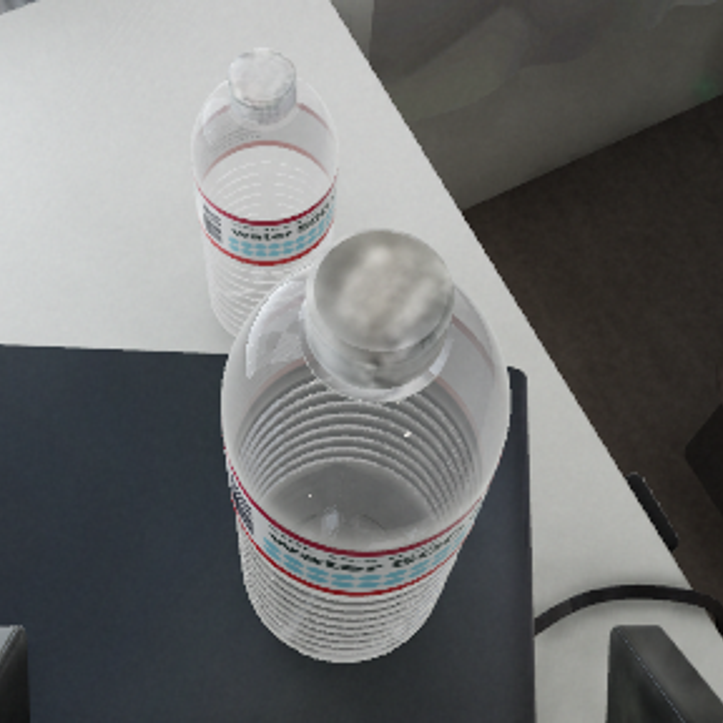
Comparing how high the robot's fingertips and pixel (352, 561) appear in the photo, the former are lower.
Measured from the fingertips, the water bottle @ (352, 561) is 0.08 m away.
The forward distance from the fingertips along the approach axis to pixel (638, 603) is 0.40 m.
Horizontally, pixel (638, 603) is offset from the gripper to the right.
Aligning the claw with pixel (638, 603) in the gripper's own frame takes 0.16 m right and 0.13 m down.
